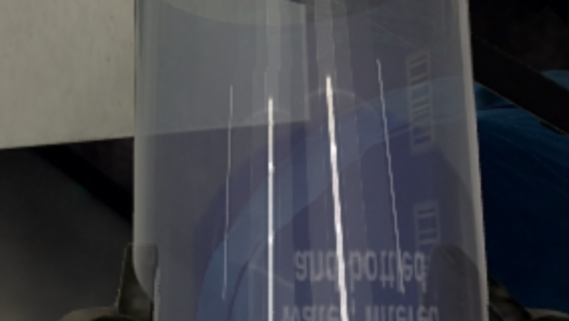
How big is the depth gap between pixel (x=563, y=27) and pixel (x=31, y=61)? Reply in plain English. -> by 94.6 centimetres
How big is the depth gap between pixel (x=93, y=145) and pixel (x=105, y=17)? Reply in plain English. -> by 90.1 centimetres
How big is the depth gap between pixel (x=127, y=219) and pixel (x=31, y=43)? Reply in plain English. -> by 83.3 centimetres
